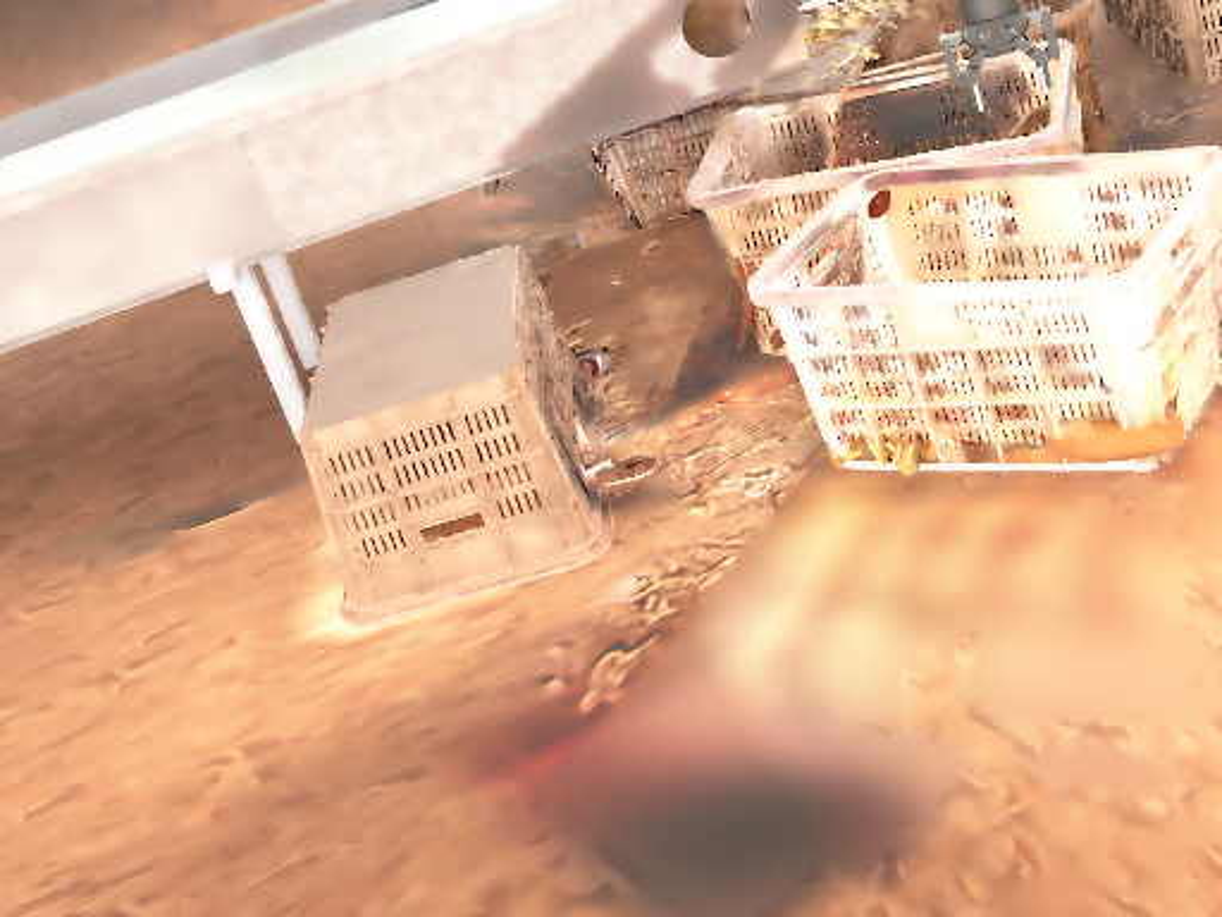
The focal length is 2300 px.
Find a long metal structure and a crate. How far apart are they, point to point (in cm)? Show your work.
Long metal structure: at (380, 156), depth ≈ 333.9 cm
Crate: at (383, 352), depth ≈ 309.4 cm
Offset across the image ≈ 29.7 cm
Depth offset = 333.9 - 309.4 = 24.5 cm
Total distance = sqrt(offset across the image^2 + depth offset^2) = sqrt(29.7^2 + 24.5^2) = 38.5 cm
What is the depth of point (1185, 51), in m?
3.719
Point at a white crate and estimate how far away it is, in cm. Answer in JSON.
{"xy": [1144, 316], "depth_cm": 263.9}
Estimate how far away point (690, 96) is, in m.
3.337
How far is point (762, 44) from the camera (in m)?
3.314
